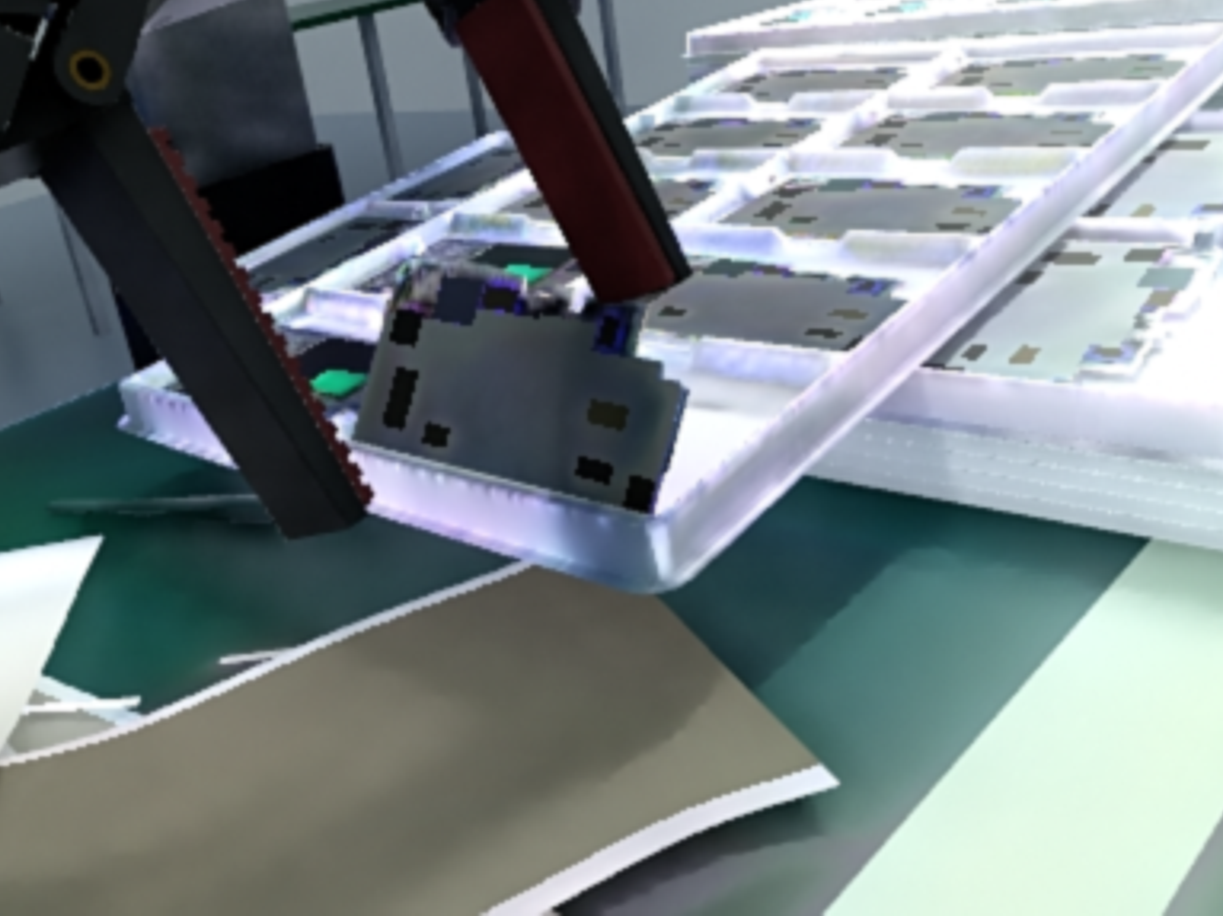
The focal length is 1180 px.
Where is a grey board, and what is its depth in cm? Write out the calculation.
Pixel: (439, 362)
Edge pixels: (505, 478), (549, 294)
Span in the image = √((549 − 505)² + (478 − 294)²) = 189 px
Real span ≈ 4.4 cm
Distance from the camera = focal length × real span / span in the image = 1180 × 4.4 / 189 = 27.5 cm
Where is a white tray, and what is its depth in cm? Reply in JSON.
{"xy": [1199, 355], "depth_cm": 28.7}
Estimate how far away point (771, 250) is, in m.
0.38
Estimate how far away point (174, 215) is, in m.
0.18
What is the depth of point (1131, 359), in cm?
28.7
